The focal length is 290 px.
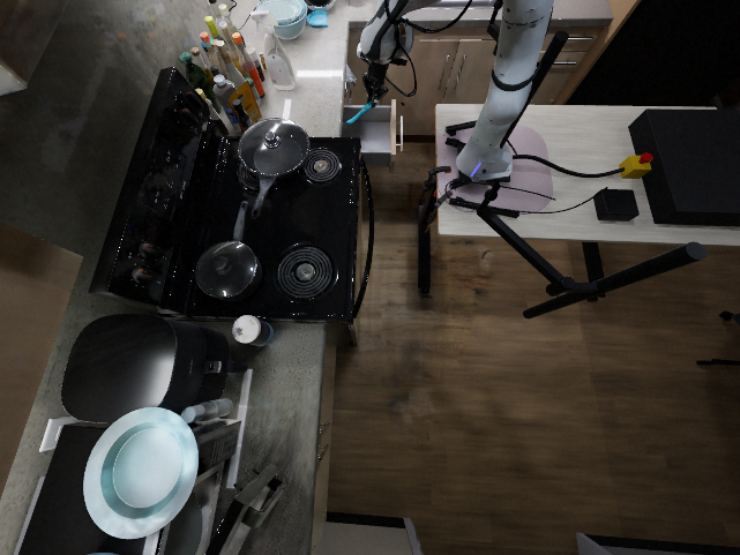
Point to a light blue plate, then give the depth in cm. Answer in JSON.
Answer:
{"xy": [161, 475], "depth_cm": 59.5}

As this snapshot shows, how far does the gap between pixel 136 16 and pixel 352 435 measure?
200.4 cm

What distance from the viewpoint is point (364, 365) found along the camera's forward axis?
5.844 ft

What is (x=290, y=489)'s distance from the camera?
83.0cm

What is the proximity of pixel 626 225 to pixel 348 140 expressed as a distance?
114.1 cm

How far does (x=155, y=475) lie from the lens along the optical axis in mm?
594

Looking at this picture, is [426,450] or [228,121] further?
[426,450]

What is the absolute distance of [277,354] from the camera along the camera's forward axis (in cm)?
95.7

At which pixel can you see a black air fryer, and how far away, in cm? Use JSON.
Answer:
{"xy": [181, 370], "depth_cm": 69.4}

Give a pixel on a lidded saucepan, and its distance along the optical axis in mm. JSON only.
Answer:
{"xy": [232, 274], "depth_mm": 874}

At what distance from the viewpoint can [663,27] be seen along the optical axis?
1.459 metres

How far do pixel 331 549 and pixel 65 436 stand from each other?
1128 mm

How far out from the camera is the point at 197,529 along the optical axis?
74.2cm

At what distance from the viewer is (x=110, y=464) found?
0.595 meters

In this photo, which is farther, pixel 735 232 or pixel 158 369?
pixel 735 232

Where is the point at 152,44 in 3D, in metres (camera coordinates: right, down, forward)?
(-0.744, -0.790, 0.970)

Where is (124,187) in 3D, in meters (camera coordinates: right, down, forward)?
(-0.688, -0.249, 0.775)

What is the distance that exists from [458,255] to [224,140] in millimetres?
1538

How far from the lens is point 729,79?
166.1cm

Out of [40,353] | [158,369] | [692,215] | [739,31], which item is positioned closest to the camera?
[40,353]
